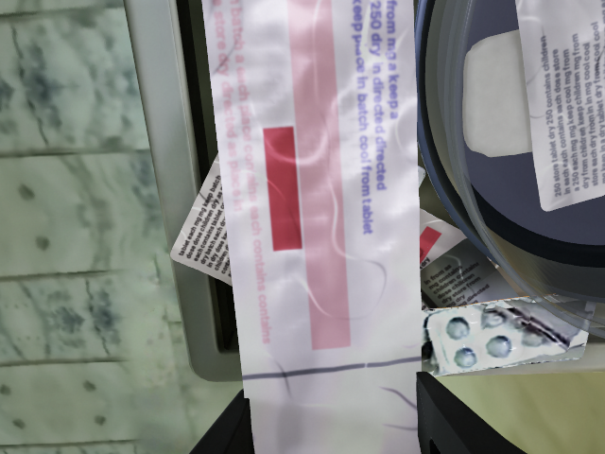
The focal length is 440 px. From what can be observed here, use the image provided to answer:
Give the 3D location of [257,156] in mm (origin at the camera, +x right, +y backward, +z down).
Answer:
(-9, -91, -15)

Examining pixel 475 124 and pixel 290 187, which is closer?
pixel 290 187

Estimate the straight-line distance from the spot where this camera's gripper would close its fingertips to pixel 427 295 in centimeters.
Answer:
10.0

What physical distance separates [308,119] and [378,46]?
0.066 ft

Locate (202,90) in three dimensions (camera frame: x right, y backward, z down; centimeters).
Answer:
(-4.2, -18.6, -5.8)

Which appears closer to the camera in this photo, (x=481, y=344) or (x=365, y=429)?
(x=365, y=429)

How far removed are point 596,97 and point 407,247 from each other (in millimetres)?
106

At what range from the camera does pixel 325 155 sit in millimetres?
92

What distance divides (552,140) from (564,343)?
0.10m

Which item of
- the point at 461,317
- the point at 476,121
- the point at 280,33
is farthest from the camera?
the point at 461,317

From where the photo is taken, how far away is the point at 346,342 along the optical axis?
0.10 meters

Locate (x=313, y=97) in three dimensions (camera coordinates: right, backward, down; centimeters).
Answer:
(0.2, -9.0, -2.7)

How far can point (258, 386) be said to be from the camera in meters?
0.10

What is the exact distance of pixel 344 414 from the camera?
0.10m

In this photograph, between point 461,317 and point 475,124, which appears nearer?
point 475,124

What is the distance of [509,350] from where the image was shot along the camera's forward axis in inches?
8.04

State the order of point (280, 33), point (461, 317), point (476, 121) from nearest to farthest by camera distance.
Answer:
point (280, 33)
point (476, 121)
point (461, 317)

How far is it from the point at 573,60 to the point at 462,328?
4.54 inches

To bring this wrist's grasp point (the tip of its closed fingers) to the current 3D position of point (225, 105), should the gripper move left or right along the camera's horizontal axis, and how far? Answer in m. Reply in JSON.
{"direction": "left", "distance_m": 0.024}

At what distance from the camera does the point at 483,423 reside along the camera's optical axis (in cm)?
7.8

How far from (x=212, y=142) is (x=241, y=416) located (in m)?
0.13

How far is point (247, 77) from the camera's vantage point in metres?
0.09

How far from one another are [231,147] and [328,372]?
0.06 metres

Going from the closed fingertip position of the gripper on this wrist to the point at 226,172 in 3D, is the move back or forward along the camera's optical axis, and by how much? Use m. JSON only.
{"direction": "back", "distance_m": 0.018}

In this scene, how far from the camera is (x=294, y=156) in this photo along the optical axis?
0.09m

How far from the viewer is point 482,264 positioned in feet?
0.62

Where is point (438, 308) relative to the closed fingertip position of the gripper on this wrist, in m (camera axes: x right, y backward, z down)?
(0.052, -0.084, -0.007)
